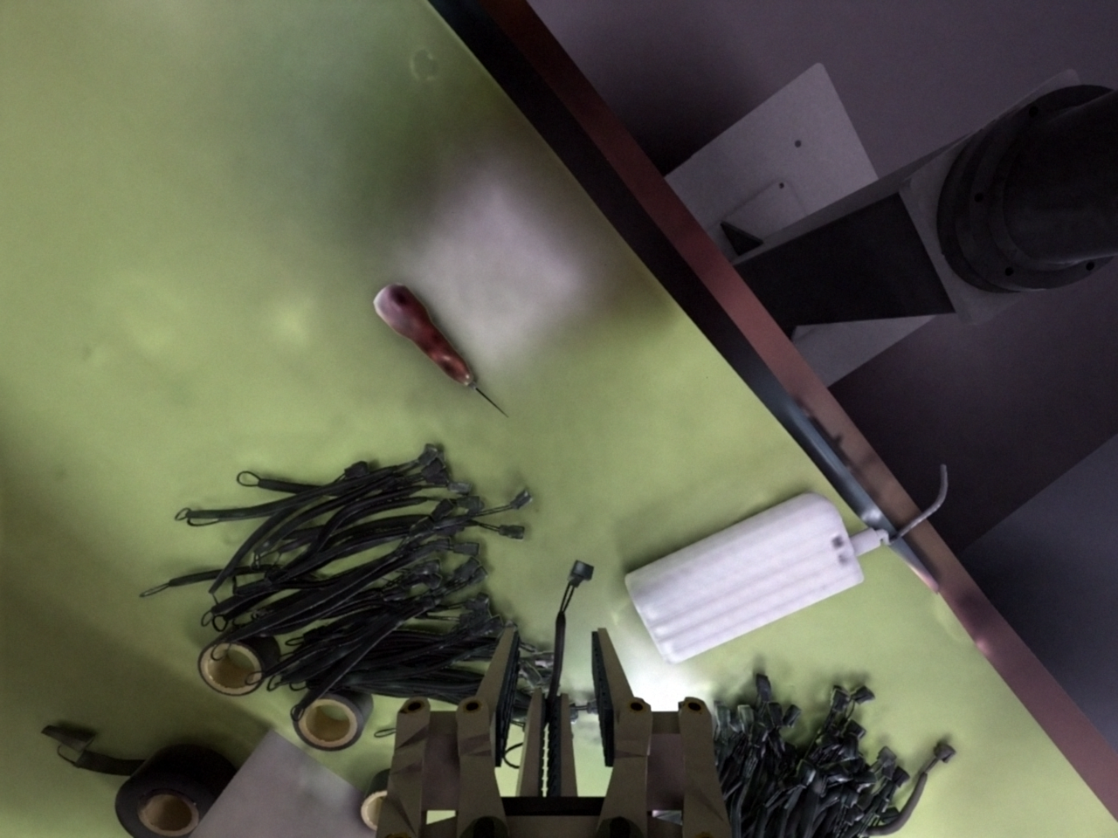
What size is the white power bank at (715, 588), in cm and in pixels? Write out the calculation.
Physical size ≈ 14.8 cm
Opposite edges: (642, 621), (846, 531)
Size in pixels = √((846 − 642)² + (621 − 531)²) = 223 px
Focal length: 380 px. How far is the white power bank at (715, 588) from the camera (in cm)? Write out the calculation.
Distance = focal length × physical size / size in pixels = 380 × 14.8 / 223 = 25.2 cm
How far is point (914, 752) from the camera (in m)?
0.325
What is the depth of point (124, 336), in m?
0.250
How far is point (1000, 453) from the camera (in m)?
1.078
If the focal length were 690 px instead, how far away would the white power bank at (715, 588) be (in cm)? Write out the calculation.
Distance = focal length × physical size / size in pixels = 690 × 14.8 / 223 = 45.8 cm
